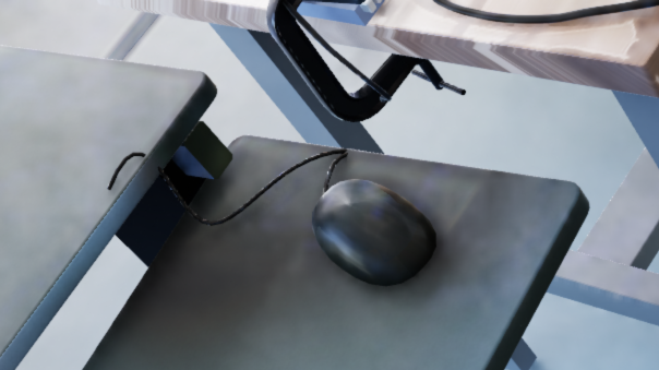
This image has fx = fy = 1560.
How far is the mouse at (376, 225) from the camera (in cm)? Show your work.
True size ~ 6.4 cm
Endpoints: (346, 271), (398, 194)
Size in pixels = sqrt((398 - 346)**2 + (271 - 194)**2) = 93 px
Distance = focal length * true size / size in pixels = 1560 * 6.4 / 93 = 107.4 cm
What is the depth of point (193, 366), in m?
1.096
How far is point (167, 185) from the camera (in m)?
1.209
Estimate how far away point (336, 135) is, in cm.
181.3
